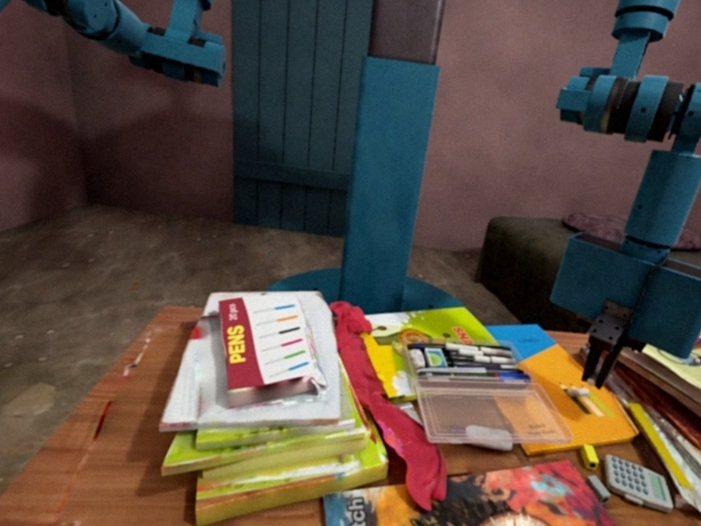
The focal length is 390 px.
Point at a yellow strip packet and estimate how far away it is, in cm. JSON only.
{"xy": [666, 458], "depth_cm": 42.6}
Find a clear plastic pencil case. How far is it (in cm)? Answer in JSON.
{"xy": [480, 421], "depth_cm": 42.8}
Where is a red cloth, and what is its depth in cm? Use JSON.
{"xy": [421, 469], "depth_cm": 36.7}
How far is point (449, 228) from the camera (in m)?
2.239
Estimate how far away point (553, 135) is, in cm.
204.5
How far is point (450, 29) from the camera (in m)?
1.893
